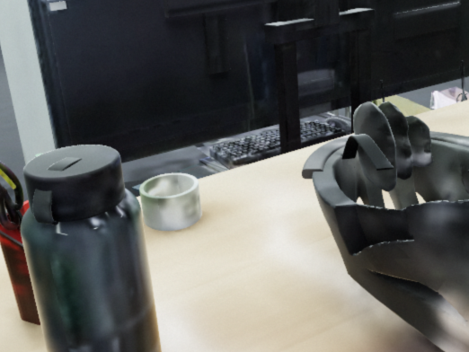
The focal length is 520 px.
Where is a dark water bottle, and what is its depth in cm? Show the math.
Location: (92, 221)
Edges: (32, 286), (149, 269)
Apparent size = √((149 - 32)² + (286 - 269)²) = 118 px
Real size ≈ 8.3 cm
Distance = focal length × real size / apparent size = 520 × 8.3 / 118 = 36.6 cm
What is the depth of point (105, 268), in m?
0.350
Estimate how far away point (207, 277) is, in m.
0.578
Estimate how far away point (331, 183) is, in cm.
50.2
